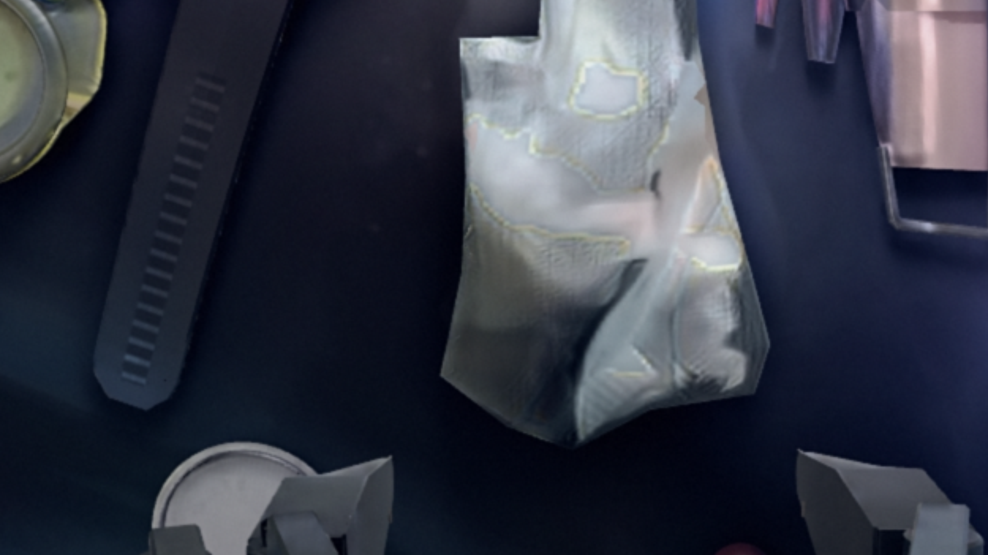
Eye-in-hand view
<question>In the left-right direction, how far is the pinkish-beige strap at (935, 3) from the fingers (inches)? Answer in JSON. Use signs: + is right.</question>
<answer>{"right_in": 2.8}</answer>
<question>What left-right shift would put the TCP in line with the pink strip at (829, 16) (inches)? Answer in JSON. Positive means right.</question>
<answer>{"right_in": 2.0}</answer>
<question>What planar nudge makes the fingers point straight at the dark grey watch at (203, 67) (inches)? Answer in JSON. Use signs: + is right and down.</question>
<answer>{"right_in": -3.1, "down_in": -2.6}</answer>
<question>Estimate how much forward motion is left before the fingertips come level with the pink strip at (829, 16). In inches, please. Answer in JSON.</question>
<answer>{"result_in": 2.7}</answer>
<question>How far does the hand have to reach forward to get level with the crumpled white tissue at (552, 258) (inches)? Answer in JSON.</question>
<answer>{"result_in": 2.2}</answer>
<question>how much left or right till im lined up with the spot at (138, 487)
In inches, please. Answer in JSON. Count right as positive.</question>
<answer>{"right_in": -4.0}</answer>
<question>Ignoring left-right and up-down, how far ahead of the fingers along the gripper's pointing direction is the dark grey watch at (203, 67) (inches)? Answer in JSON.</question>
<answer>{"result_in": 2.5}</answer>
